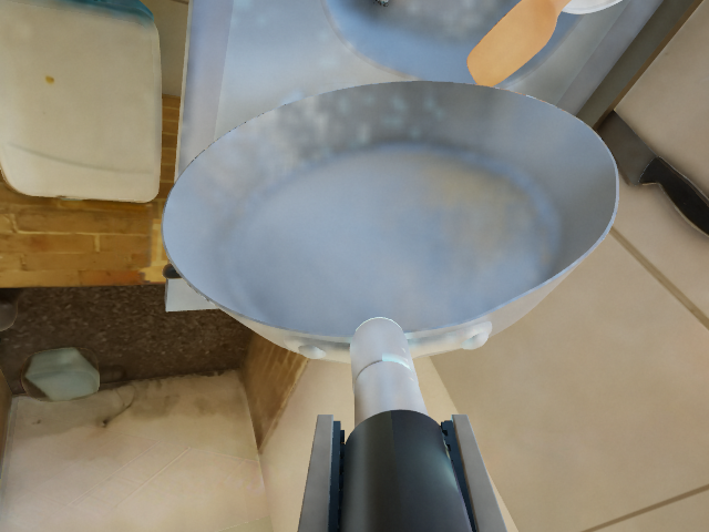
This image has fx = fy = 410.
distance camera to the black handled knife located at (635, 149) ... 53.8 cm
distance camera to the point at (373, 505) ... 8.4 cm
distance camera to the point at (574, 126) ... 29.9 cm
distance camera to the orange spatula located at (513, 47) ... 40.9 cm
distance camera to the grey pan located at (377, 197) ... 35.9 cm
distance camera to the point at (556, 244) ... 28.2 cm
